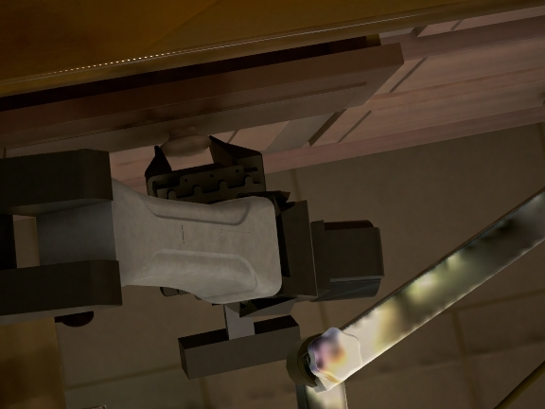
d_depth(pixel <164, 85>, pixel <178, 211>):
0.28 meters
pixel <226, 240> z distance from camera:
1.14 meters
pixel <477, 183> rearward offset from pixel <255, 233>:
1.07 meters
pixel <517, 374> distance to camera:
2.21 meters
pixel <149, 61> camera range:
1.27 meters
